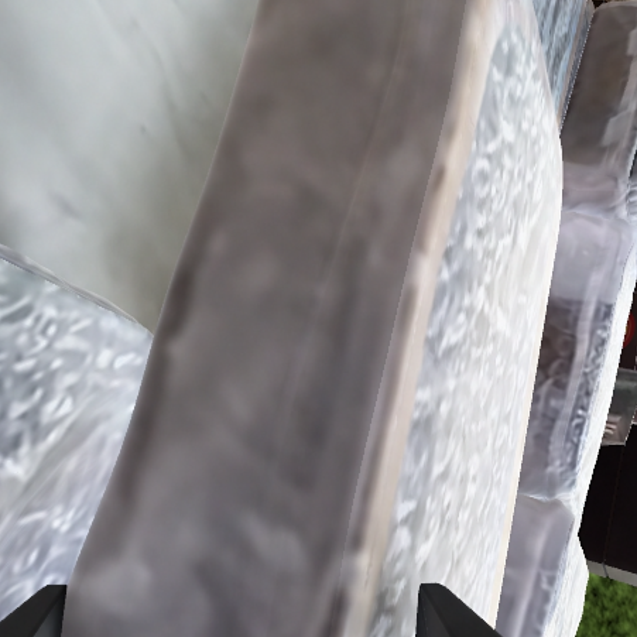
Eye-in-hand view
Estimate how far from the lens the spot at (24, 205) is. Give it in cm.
20 cm

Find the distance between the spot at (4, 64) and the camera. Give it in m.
0.19 m

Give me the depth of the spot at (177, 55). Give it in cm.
25 cm

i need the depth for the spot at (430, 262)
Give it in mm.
112 mm

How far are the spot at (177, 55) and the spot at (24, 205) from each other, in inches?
3 in

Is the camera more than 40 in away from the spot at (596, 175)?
nope

